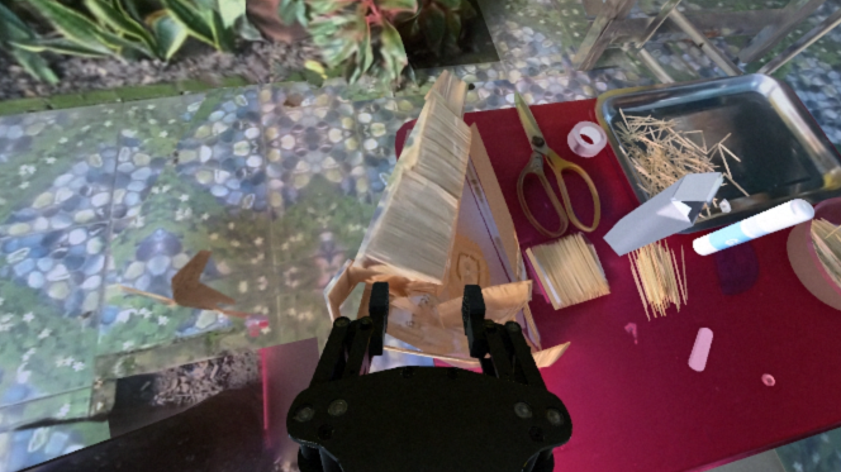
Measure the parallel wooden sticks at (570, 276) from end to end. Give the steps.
Physical span ≈ 7.1 cm
Endpoints: (556, 239), (580, 302)
Apparent span = √((580 - 556)² + (302 - 239)²) = 67 px
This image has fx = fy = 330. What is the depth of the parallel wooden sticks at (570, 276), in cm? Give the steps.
Depth = focal length × physical span / apparent span = 330 × 7.1 / 67 = 35.0 cm
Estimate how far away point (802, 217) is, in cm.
29.1
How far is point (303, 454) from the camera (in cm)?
11.2
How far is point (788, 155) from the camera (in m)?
0.455
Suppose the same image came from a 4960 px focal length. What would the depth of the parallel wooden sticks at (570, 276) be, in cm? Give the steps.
Depth = focal length × physical span / apparent span = 4960 × 7.1 / 67 = 525.6 cm
